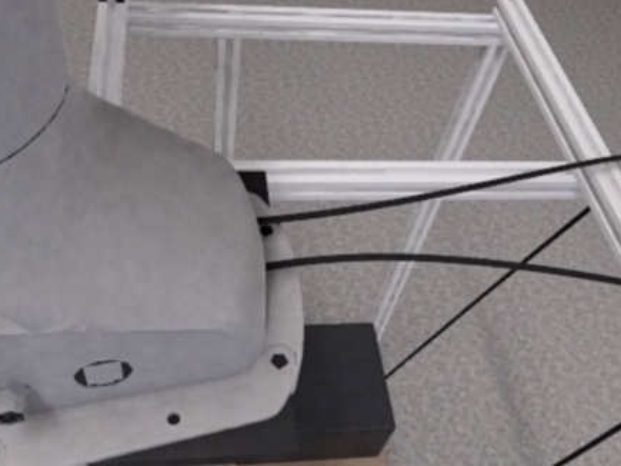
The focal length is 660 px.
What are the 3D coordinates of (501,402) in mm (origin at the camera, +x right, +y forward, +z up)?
(317, 1109, -281)

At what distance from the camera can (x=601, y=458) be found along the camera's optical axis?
1.073 m

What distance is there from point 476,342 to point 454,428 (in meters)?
0.172

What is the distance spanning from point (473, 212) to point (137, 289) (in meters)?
1.201

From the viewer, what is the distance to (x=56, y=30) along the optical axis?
0.201 m

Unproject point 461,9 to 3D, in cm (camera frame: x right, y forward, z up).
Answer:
(41.8, 185.6, 62.0)

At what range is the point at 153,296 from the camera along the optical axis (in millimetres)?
247

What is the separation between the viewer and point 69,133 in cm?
22.3

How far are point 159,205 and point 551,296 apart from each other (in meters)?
1.139

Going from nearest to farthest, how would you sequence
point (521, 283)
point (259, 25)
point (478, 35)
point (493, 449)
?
point (259, 25), point (478, 35), point (493, 449), point (521, 283)

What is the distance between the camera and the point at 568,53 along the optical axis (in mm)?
1788

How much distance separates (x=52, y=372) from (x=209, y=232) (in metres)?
0.083

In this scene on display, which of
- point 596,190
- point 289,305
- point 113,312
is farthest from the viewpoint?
point 596,190

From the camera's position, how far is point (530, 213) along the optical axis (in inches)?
54.88

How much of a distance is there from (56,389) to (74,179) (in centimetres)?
9.4

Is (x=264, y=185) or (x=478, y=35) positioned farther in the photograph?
(x=478, y=35)

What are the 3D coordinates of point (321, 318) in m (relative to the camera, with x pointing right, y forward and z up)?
(0.020, 1.162, -0.150)

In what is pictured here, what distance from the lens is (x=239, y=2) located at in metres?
1.736

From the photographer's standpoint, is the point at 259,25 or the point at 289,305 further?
the point at 259,25

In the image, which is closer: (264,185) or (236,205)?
(236,205)

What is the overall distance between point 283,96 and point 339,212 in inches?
47.04

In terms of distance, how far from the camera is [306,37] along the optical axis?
57.4 centimetres

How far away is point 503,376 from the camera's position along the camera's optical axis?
1140 millimetres
